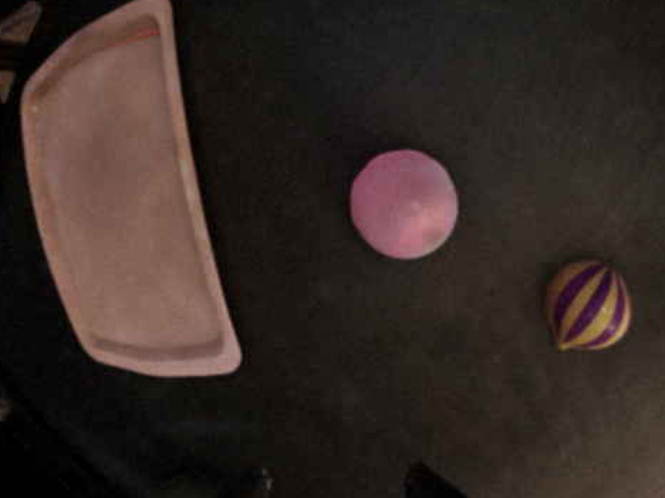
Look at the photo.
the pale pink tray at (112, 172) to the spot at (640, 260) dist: 302 millimetres.
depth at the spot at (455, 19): 115 millimetres.
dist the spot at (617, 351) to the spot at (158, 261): 280 millimetres.
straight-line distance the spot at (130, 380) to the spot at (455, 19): 310 millimetres.
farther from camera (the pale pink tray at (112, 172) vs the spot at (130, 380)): The spot at (130, 380).
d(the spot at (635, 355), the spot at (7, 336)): 589 millimetres.
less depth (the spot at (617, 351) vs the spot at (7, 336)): The spot at (617, 351).
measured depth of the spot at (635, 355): 144 millimetres.
